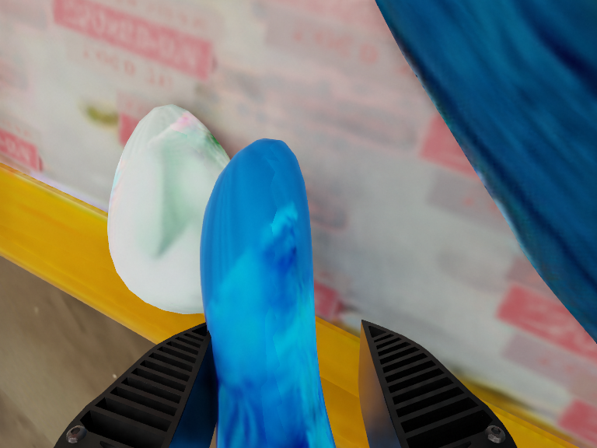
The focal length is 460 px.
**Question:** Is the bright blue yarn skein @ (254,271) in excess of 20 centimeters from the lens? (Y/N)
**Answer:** N

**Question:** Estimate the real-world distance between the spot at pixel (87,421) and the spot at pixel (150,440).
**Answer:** 1.6 centimeters

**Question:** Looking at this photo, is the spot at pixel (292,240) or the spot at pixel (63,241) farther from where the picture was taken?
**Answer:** the spot at pixel (63,241)

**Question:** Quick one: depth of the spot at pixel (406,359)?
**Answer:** 11.7 centimeters

